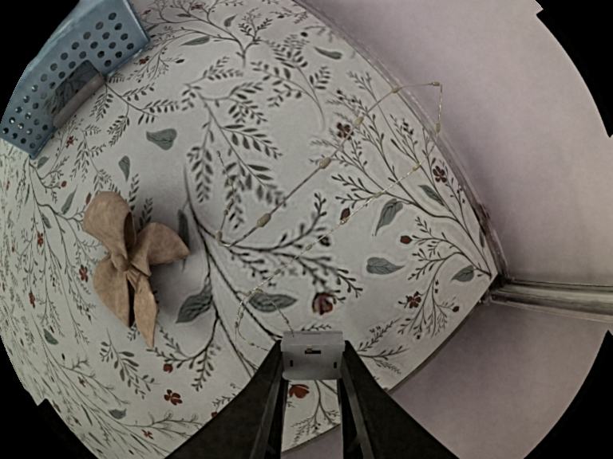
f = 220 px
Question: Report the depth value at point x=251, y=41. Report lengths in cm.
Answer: 15.6 centimeters

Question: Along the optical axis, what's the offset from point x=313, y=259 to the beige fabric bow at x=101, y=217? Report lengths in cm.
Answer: -5.8 centimeters

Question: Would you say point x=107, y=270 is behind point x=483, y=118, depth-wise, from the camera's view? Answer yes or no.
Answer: No

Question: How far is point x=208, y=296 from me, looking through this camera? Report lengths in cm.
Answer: 13.6 centimeters

